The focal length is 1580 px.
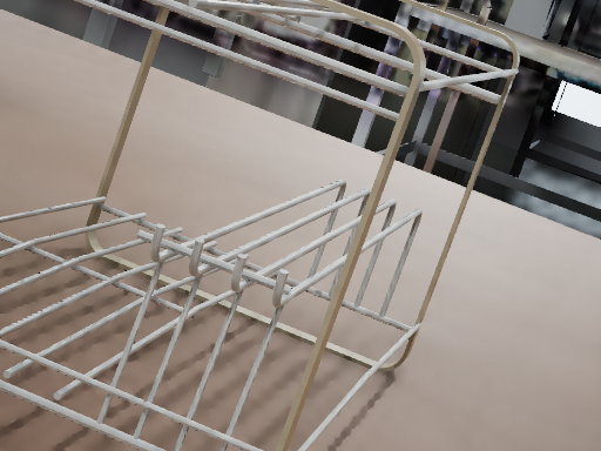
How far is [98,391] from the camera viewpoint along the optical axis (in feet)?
1.973

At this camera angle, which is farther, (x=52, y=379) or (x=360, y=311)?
(x=360, y=311)

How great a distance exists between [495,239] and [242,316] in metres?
0.547

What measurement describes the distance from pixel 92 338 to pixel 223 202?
0.395 metres

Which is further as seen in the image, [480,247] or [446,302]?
[480,247]

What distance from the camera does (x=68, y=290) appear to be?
28.43 inches

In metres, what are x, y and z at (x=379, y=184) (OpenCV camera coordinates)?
(0.023, -0.012, 0.459)

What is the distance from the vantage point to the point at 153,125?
1254 mm

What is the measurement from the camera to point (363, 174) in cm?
138.8

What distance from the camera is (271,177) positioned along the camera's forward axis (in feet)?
3.955

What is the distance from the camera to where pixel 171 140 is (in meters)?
1.214

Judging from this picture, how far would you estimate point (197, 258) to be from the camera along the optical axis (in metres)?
0.475

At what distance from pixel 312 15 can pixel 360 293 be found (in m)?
0.182

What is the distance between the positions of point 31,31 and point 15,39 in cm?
9.7

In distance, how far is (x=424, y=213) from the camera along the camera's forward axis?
1.294 metres

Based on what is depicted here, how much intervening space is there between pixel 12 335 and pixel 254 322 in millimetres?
175

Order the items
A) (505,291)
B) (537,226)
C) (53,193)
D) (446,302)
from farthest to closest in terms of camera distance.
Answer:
(537,226) → (505,291) → (446,302) → (53,193)

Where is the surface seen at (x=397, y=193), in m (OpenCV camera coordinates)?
(0.083, -0.028, 1.350)

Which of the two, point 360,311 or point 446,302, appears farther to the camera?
point 446,302

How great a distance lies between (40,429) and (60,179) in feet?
1.399

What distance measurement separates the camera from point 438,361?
829mm

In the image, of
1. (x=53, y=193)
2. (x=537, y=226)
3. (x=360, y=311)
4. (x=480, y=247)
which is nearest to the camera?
(x=360, y=311)

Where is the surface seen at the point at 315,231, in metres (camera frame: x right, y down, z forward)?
(0.010, 0.004, 1.062)
